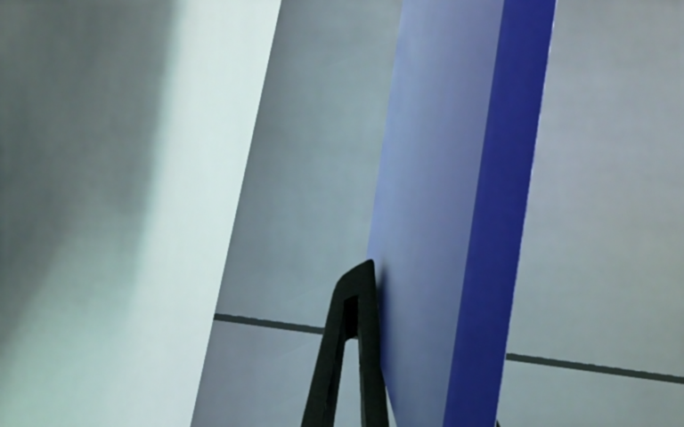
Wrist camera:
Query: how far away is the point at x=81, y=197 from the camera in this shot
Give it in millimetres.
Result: I'd estimate 119 millimetres.
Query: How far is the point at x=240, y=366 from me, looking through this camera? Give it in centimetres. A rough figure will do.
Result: The depth is 28 centimetres.
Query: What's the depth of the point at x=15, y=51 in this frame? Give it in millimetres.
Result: The point at x=15, y=51 sits about 90 millimetres away.
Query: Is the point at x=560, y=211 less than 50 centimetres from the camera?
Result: yes
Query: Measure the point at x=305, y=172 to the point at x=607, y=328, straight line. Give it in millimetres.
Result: My estimate is 183 millimetres.
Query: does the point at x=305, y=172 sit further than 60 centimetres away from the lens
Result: no
